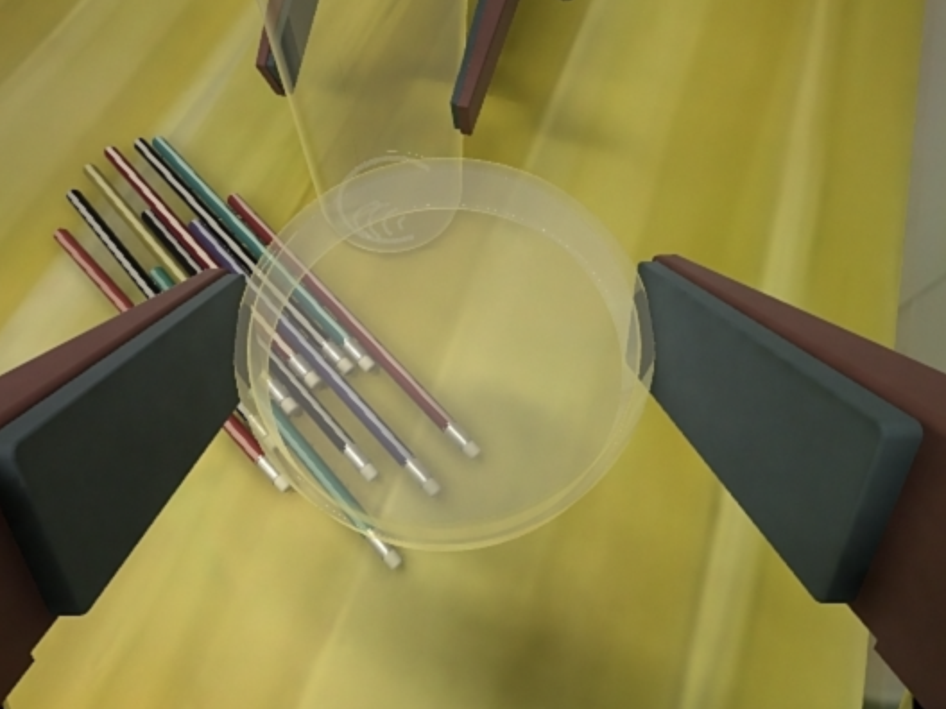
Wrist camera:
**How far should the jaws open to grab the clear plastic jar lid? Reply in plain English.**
It's about 6.9 cm across.

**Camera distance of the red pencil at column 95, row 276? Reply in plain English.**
26.0 cm.

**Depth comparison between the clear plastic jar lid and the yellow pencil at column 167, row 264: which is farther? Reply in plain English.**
That would be the yellow pencil.

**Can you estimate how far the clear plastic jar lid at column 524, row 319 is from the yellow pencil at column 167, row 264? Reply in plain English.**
I'd say 22.7 cm.

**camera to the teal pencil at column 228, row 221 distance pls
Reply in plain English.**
Close to 27.1 cm.

